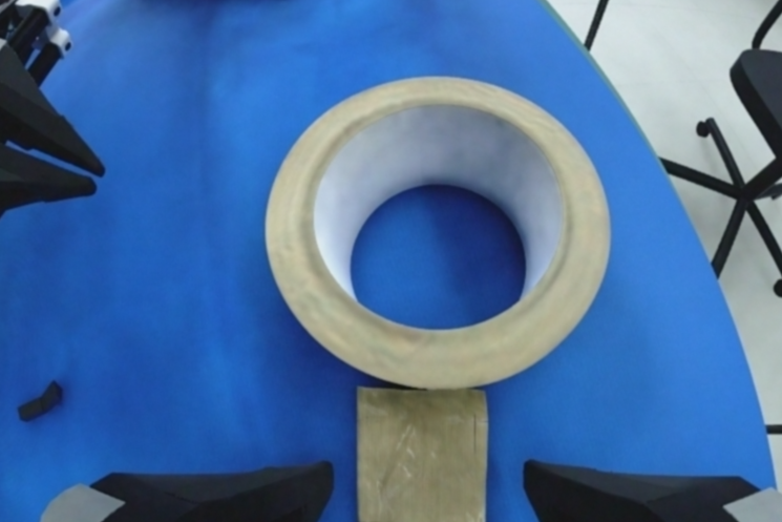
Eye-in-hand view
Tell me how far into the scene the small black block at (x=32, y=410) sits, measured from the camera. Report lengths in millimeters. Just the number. 134
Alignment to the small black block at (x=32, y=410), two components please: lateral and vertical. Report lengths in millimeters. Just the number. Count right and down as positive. [-232, 11]
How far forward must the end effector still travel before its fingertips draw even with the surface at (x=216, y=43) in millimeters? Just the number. 102
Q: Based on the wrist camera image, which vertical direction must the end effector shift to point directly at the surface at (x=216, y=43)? up
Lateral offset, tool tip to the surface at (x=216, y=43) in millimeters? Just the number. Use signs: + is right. -153
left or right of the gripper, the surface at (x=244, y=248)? left
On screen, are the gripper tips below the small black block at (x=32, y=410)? yes
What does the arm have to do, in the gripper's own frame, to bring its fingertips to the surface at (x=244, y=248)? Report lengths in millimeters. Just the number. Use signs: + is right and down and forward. [-86, -80, 47]
